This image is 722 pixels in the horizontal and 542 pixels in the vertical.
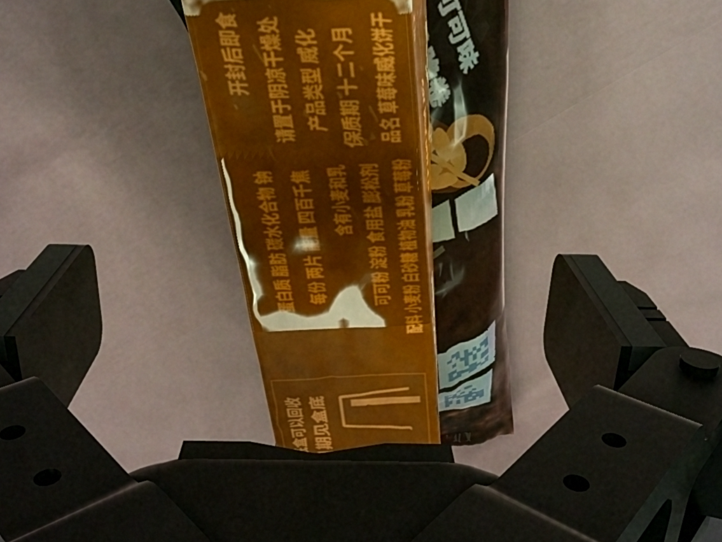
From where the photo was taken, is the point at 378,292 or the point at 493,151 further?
the point at 493,151

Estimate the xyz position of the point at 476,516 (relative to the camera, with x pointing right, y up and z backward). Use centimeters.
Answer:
(1.0, -2.1, -6.7)

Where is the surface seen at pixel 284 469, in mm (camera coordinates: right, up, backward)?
(-8, -21, -85)

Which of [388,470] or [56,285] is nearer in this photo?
[388,470]

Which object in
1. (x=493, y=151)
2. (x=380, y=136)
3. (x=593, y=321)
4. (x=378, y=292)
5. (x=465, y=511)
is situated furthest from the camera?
(x=493, y=151)

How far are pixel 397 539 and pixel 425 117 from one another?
0.142 metres

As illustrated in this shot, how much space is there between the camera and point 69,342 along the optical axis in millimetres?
132

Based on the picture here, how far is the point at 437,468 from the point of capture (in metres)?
0.086

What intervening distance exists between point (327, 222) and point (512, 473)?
121 millimetres

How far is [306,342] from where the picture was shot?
0.689ft

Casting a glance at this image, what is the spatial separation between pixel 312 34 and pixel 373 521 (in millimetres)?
117

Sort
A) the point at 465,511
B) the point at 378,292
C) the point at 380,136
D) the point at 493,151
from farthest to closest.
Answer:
the point at 493,151
the point at 378,292
the point at 380,136
the point at 465,511

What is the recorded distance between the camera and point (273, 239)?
19.3cm

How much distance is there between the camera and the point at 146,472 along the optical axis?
0.276 feet

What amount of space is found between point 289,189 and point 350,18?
0.138ft

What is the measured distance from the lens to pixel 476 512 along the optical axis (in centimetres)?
6.8

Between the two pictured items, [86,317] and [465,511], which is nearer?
[465,511]

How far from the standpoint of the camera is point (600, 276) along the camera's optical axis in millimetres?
134

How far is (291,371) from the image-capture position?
0.215m

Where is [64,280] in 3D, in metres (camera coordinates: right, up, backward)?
(-0.049, -0.002, -0.129)

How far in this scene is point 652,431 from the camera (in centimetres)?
8.3

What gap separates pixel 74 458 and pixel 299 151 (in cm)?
11.5
